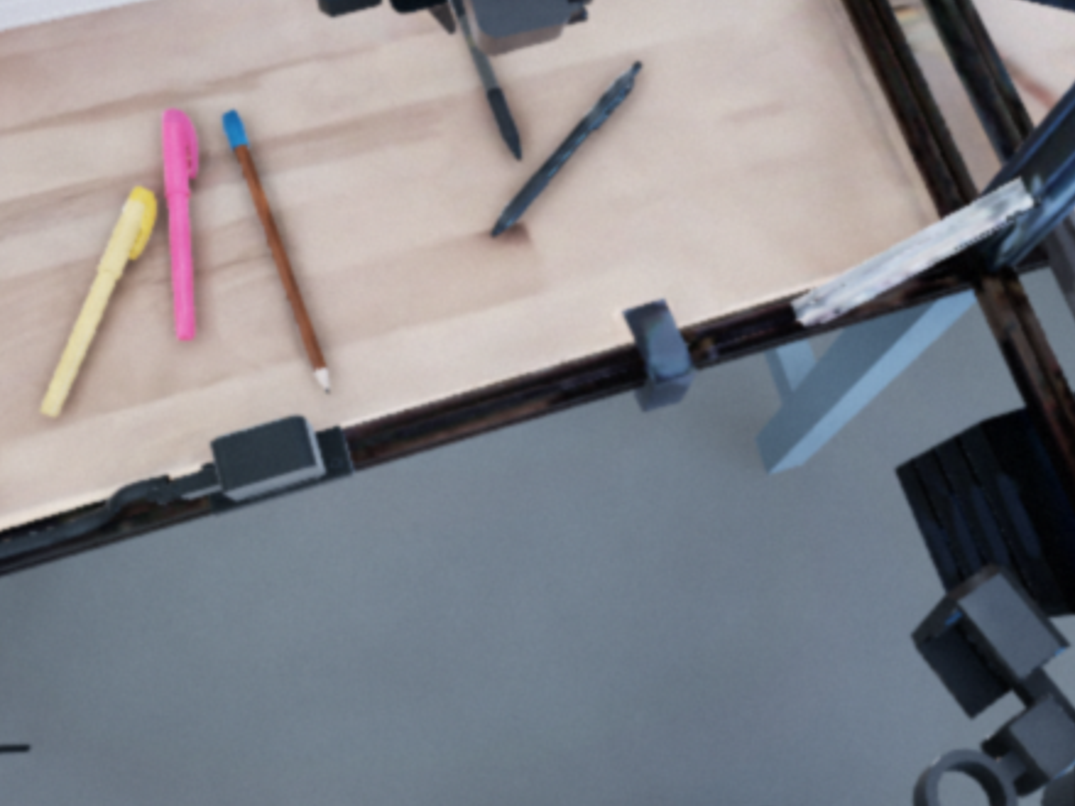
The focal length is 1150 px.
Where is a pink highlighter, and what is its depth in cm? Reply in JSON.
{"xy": [177, 143], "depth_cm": 66.0}
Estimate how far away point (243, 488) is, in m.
0.569
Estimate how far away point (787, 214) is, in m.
0.701
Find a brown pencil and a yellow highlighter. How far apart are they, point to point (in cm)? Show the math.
Brown pencil: at (228, 128), depth ≈ 66.9 cm
Yellow highlighter: at (145, 202), depth ≈ 64.8 cm
Difference in the image plane ≈ 6.0 cm
Depth difference = 66.9 - 64.8 = 2.1 cm
Straight-line distance = √(difference in the image plane² + depth difference²) = √(6.0² + 2.1²) = 6.4 cm
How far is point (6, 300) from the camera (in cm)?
63.1
